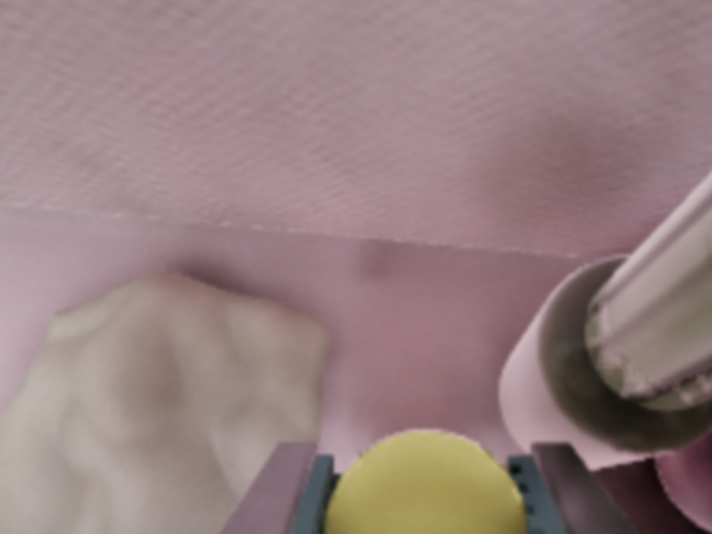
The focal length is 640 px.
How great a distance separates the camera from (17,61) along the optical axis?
0.092 m

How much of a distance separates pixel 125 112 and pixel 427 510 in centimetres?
7.3

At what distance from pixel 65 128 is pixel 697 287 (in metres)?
0.096

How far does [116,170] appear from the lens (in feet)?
0.388

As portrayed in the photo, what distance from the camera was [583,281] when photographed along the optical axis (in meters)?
0.080

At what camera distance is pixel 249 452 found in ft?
0.358

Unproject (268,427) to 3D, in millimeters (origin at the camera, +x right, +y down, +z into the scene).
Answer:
(-14, 29, 112)

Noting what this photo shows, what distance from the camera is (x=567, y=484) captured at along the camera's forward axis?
6.2 cm

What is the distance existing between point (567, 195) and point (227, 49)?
5.7cm

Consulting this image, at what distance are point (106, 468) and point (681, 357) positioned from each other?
8.4cm

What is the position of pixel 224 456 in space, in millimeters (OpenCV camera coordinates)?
(-22, 33, 110)

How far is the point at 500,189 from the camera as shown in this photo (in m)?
0.105

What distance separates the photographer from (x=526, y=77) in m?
0.079

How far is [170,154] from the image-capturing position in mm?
110

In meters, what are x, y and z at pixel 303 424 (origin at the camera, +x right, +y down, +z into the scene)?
(-0.009, 0.029, 0.114)

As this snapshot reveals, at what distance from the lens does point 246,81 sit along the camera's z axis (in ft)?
0.289
